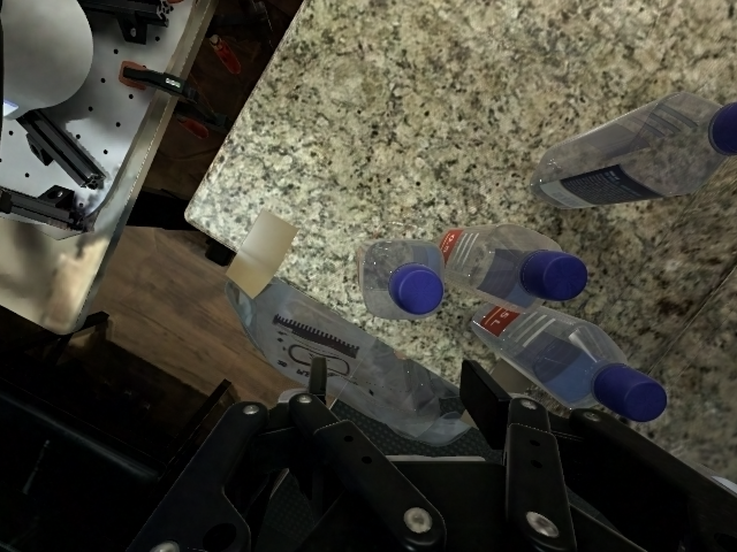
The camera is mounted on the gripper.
Of the point at (546,270) and the blue capped water bottle at (574,360), the one farther from the camera is the blue capped water bottle at (574,360).
Of the point at (682,438) and the point at (632,285), the one farther from the camera is the point at (632,285).
Of the point at (62,96) and the point at (77,228), the one farther from the camera is the point at (77,228).
In camera coordinates, the point at (451,73) has a depth of 34.5 cm.
Measured point to point, the point at (632,285) and the blue capped water bottle at (574,360) are 21.5 cm apart.
Measured from the camera, the point at (250,176) is 34.0 cm away.
Straight-line distance, the point at (682,438) to the point at (250,176): 47.2 cm.
